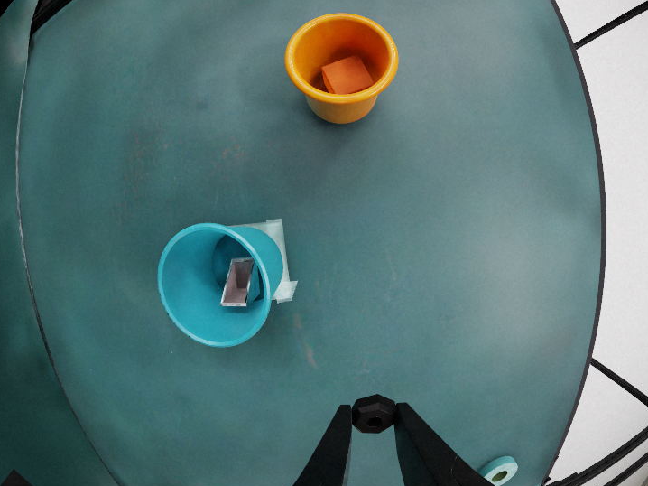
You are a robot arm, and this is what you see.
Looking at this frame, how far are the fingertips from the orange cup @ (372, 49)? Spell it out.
One hundred eighty-nine millimetres.
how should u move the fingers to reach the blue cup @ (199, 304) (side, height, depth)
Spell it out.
One hundred two millimetres left, ten millimetres up, seventy-four millimetres forward.
